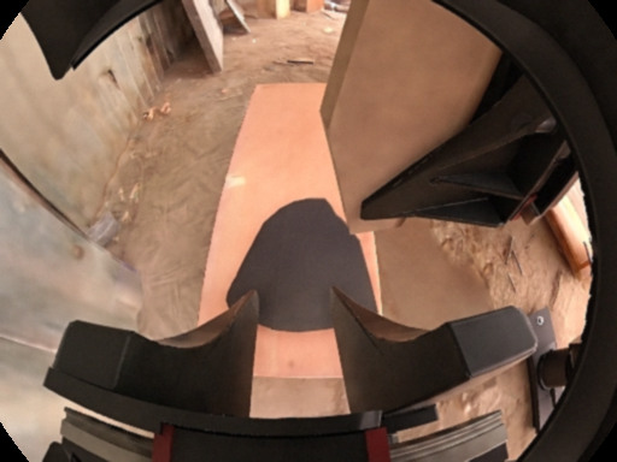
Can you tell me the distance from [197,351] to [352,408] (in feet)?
0.264

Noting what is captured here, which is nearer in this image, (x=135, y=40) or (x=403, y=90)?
(x=403, y=90)

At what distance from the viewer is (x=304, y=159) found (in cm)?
23.1

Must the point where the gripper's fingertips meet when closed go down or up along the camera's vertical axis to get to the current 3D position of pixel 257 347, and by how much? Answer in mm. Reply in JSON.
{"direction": "down", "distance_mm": 44}

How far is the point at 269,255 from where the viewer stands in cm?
17.9

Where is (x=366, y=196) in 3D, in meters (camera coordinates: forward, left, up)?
(0.104, -0.025, 0.015)

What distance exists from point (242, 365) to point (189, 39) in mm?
1407

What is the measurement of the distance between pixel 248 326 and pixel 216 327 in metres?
0.035

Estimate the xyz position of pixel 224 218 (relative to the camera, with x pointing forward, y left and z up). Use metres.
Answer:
(0.198, 0.069, 0.010)

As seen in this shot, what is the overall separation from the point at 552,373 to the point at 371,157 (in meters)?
0.418

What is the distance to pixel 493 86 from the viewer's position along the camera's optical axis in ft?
0.252

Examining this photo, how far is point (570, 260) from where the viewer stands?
31.3cm

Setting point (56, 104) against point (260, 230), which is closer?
point (260, 230)

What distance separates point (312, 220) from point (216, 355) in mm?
137

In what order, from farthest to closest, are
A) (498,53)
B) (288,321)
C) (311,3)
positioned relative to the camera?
(311,3), (288,321), (498,53)

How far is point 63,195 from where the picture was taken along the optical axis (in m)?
0.293

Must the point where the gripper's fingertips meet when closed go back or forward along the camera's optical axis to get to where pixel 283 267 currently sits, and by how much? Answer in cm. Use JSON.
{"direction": "forward", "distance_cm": 3.3}

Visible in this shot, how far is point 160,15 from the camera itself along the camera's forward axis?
0.563 m

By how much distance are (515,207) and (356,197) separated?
80 mm

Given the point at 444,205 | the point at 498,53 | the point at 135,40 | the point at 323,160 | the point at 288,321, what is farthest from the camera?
the point at 135,40

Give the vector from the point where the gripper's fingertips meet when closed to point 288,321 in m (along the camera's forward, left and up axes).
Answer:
(0.015, 0.004, -0.028)

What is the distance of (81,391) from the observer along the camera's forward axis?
0.071 feet

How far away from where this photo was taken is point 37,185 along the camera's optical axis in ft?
0.730

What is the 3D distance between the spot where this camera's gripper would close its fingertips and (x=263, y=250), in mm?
50

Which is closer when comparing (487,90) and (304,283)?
(487,90)

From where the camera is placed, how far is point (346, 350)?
4.14 inches

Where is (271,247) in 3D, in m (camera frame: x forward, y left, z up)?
(0.183, 0.027, -0.012)
